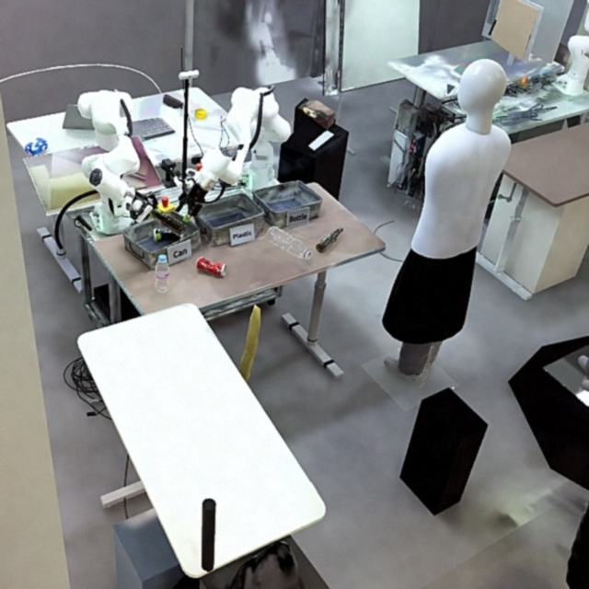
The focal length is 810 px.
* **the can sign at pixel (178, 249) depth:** 349 cm.
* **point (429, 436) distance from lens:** 352 cm.
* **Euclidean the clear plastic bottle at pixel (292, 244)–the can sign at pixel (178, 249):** 50 cm.
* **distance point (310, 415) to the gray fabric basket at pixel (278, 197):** 110 cm.
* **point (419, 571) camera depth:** 344 cm.
